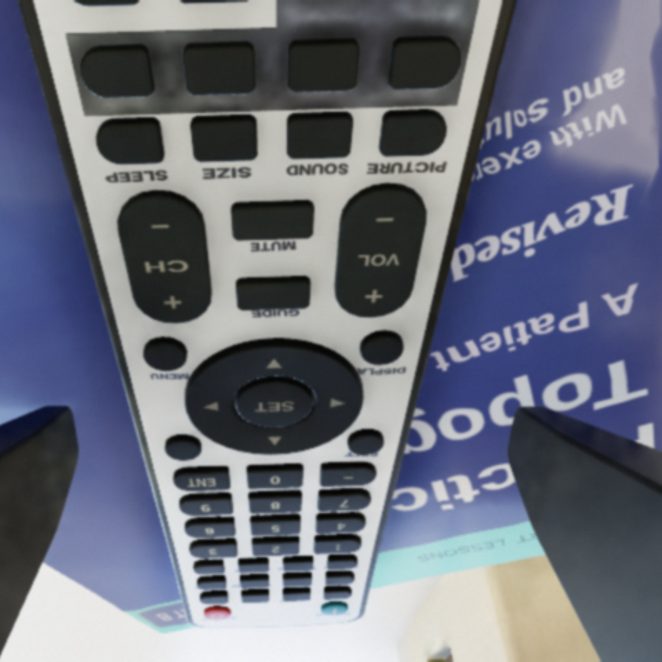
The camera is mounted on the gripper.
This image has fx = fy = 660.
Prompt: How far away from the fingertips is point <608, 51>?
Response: 71 millimetres.

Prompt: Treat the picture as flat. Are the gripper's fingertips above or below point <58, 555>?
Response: Above.

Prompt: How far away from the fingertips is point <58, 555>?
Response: 117 millimetres.

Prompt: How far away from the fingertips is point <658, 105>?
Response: 73 millimetres.

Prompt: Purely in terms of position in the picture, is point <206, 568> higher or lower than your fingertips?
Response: Lower.

